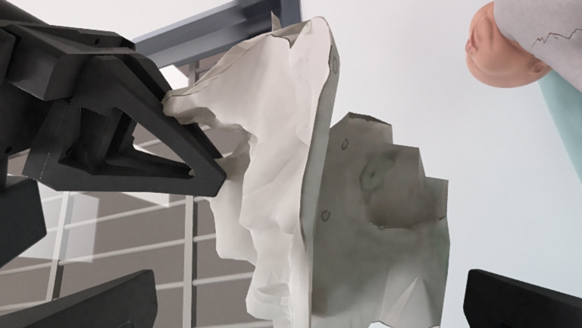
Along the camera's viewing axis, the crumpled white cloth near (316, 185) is 7.4 cm out.
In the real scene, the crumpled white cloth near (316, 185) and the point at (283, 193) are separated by 5.8 cm, point to point.
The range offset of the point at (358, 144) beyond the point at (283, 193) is 5.0 cm.
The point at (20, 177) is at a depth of 20.8 cm.
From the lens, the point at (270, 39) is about 15.8 cm away.
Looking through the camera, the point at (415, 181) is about 16.8 cm away.
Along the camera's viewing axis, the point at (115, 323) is 7.7 cm out.
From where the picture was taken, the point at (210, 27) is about 95.6 cm away.
